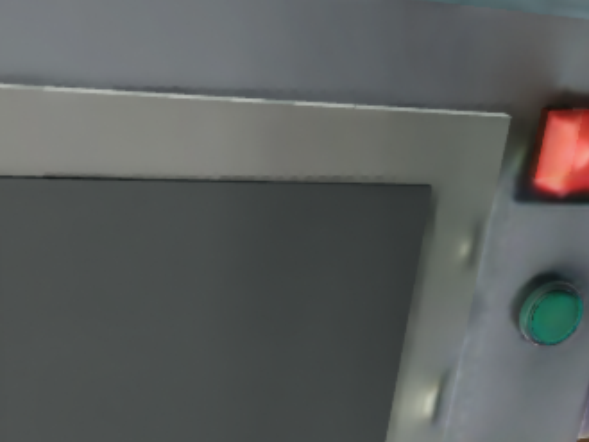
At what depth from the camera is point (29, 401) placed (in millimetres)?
189

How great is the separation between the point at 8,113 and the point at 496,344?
0.125 m

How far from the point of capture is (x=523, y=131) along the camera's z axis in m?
0.201

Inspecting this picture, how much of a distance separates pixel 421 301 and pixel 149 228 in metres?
0.066

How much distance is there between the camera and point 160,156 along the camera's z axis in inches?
7.00

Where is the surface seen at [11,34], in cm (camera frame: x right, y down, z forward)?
(-4.8, -3.2, 16.5)

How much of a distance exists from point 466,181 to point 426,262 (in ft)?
0.067

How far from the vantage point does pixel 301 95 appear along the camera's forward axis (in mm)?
184

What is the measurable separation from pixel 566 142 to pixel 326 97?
0.059 m

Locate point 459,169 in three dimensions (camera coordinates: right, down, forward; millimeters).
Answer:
(36, -11, 197)

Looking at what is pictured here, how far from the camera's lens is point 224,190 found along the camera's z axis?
18.2 centimetres

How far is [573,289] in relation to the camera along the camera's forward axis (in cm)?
22.0

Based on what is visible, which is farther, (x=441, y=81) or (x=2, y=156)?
(x=441, y=81)

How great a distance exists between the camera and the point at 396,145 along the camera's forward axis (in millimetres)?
191

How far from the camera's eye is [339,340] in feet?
0.670
